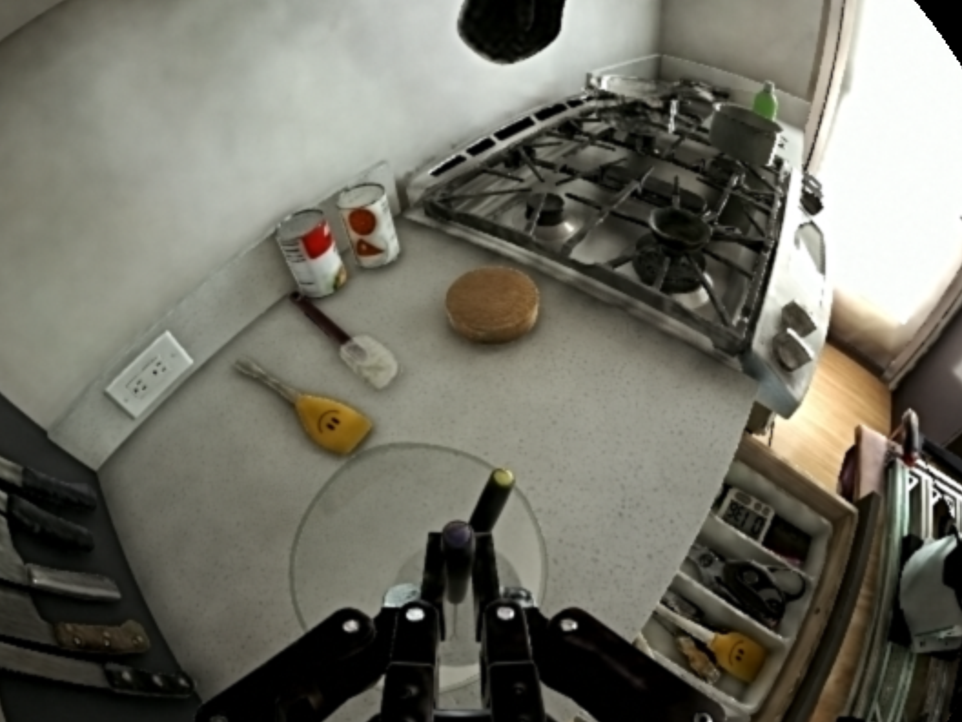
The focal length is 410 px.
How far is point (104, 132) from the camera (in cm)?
29.0
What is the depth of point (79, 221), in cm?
31.9
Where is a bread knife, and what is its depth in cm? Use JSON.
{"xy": [143, 682], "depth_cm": 21.0}
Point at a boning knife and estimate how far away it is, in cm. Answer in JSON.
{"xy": [4, 502], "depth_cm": 20.4}
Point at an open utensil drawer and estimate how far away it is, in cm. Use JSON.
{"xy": [824, 649], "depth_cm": 25.5}
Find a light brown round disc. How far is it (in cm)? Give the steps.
Pixel: (503, 314)
Edges: (446, 305), (537, 305)
Size in pixels = 537 - 446 = 91 px
Real size ≈ 10.8 cm
Depth = focal length · real size / size in pixels = 410 · 10.8 / 91 = 48.7 cm
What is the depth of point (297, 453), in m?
0.436
